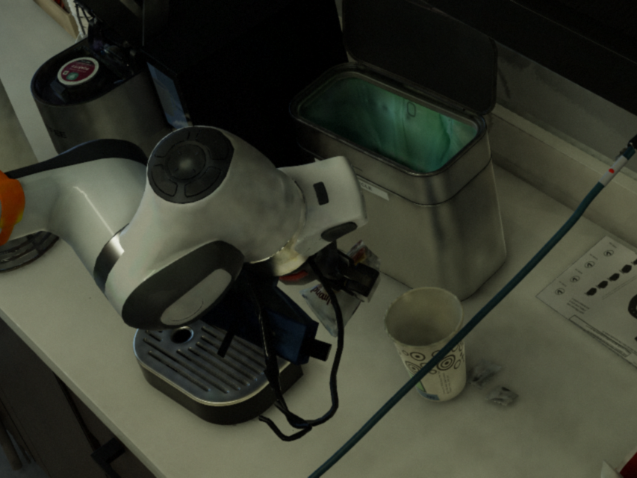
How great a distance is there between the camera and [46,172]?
115.5 centimetres

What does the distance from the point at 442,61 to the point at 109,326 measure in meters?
0.55

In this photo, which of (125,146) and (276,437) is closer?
(125,146)

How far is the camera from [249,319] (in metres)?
1.23

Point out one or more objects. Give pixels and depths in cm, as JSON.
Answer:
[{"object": "black round openwork stand", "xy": [31, 239], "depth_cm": 186.7}]

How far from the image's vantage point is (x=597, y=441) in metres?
1.50

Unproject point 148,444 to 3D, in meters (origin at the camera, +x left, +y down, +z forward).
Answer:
(0.199, 0.239, 1.618)

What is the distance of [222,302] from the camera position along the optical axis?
1.24 meters

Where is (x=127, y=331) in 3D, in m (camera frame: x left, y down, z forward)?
(0.242, 0.117, 1.755)

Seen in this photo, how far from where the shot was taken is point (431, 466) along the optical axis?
1.52 m

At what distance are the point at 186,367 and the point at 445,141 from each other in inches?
16.05

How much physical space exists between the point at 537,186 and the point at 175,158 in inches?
31.28

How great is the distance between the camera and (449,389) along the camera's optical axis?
1.56 m

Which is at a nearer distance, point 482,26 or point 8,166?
point 482,26

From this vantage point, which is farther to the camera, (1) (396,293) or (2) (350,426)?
(1) (396,293)

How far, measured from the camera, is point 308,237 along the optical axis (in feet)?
3.92

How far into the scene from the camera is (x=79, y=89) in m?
1.64

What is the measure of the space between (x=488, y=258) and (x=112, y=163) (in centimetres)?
63.7
